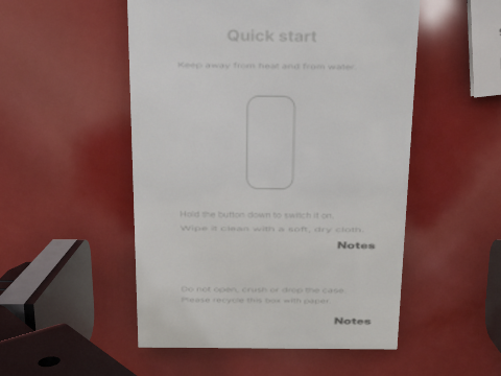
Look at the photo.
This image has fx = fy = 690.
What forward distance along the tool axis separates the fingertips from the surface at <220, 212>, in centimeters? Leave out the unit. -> 2.7
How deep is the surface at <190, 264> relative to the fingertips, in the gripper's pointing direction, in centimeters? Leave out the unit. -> 2.7
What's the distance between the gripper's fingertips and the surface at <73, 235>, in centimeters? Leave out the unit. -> 6.3
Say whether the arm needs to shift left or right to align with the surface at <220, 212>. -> left
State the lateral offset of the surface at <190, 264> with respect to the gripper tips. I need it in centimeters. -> 2.5 left
